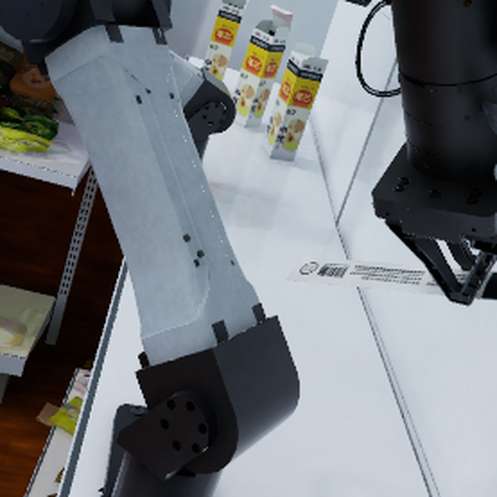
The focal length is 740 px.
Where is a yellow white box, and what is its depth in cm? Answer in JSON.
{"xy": [261, 51], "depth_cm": 132.0}
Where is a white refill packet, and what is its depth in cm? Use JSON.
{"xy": [417, 282], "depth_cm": 46.9}
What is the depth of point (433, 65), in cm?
34.0
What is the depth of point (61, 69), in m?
0.44
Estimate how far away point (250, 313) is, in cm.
44.5
